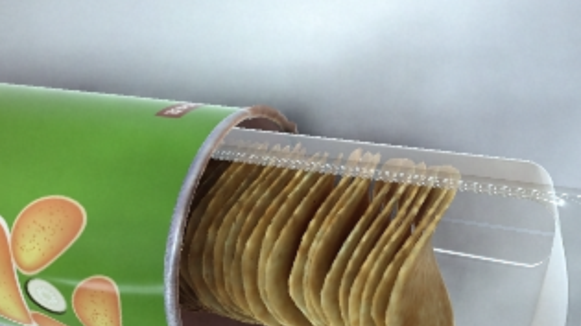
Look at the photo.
Checking: how far is the stacked crisps @ (332, 277) from the point at (277, 253) (inches)?
0.6 inches
The point at (533, 111) vs the stacked crisps @ (332, 277): how much deeper into the scene is the first (inches)?
1.1 inches
How much distance lies between the point at (58, 301) and the point at (211, 140), point to point (inches)?
2.0 inches
Tell which is farther away: the point at (345, 41) or the point at (277, 253).
the point at (345, 41)
Tell me the distance from the viewpoint to the point at (237, 52). (Unit: inches)
8.0 inches
Under 4 inches from the camera, the point at (211, 140)?
no
Which one is closer up, the point at (58, 301) or the point at (26, 91)?
the point at (58, 301)
